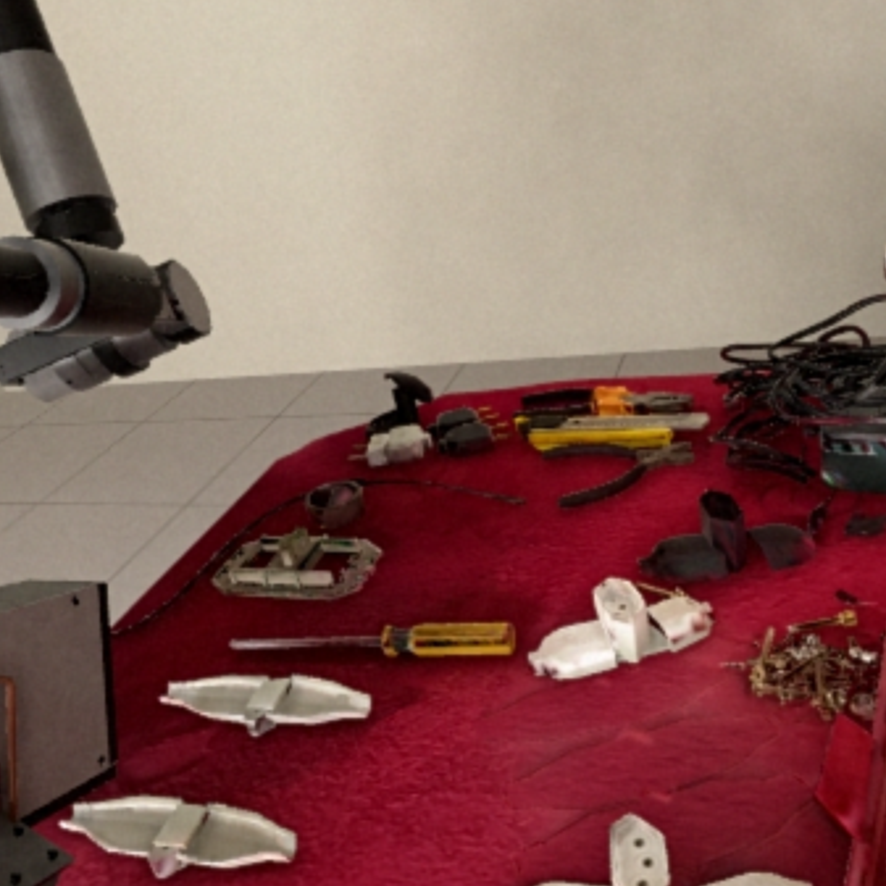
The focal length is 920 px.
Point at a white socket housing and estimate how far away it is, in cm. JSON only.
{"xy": [621, 611], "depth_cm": 50.4}
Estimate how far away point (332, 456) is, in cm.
79.9
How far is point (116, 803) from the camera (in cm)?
45.9
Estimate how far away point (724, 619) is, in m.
0.515
